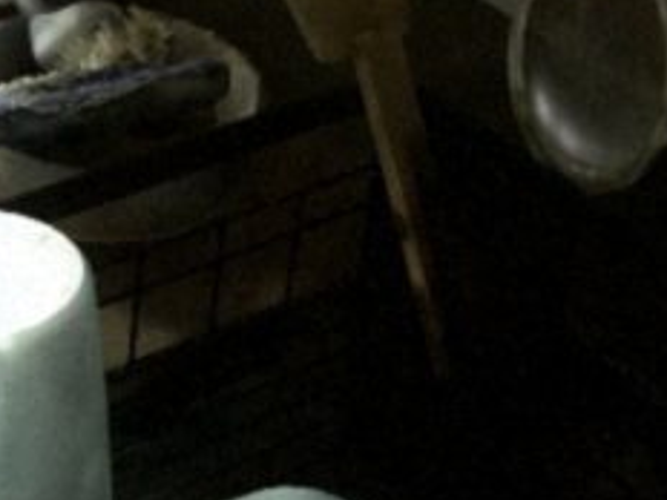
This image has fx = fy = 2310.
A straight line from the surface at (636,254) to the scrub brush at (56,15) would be 28 centimetres long.
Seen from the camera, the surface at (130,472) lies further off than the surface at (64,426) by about 13 centimetres.
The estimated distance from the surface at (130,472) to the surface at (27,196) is 11 centimetres.
